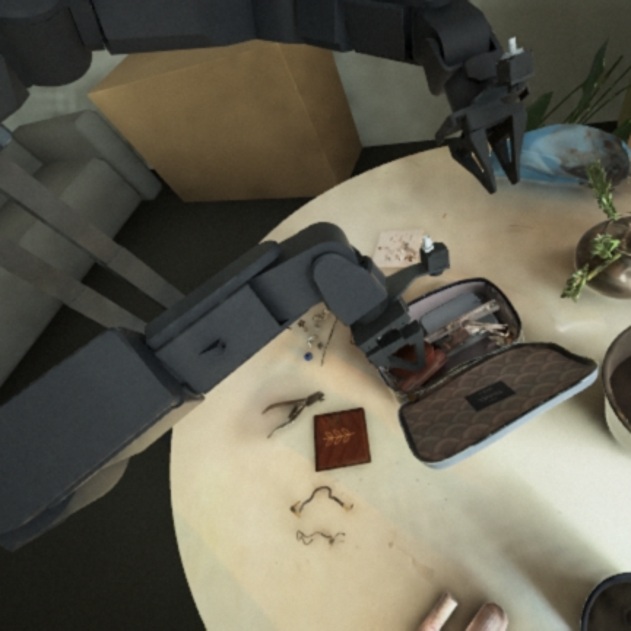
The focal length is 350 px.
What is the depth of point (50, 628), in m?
1.183
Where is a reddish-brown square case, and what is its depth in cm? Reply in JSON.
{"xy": [333, 433], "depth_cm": 47.7}
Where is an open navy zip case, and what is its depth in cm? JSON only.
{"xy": [501, 403], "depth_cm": 34.1}
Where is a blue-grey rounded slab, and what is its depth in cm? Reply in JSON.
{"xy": [463, 306], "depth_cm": 50.1}
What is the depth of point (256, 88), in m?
1.461
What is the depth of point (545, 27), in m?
1.322
